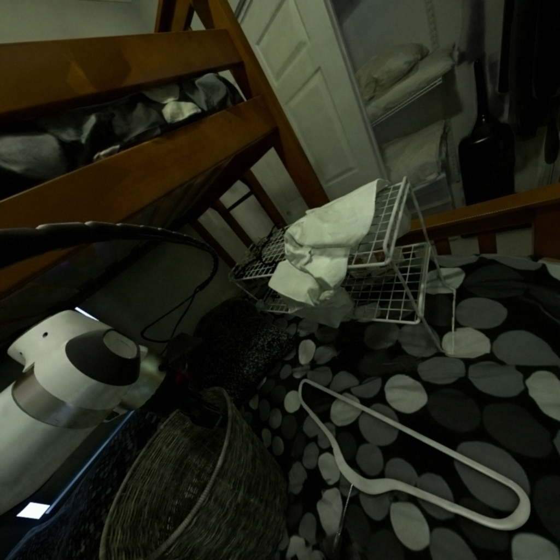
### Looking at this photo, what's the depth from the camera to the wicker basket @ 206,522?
29.0 cm

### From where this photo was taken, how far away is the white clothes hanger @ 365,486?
35.8 cm

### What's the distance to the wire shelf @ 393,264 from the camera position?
30.8 cm

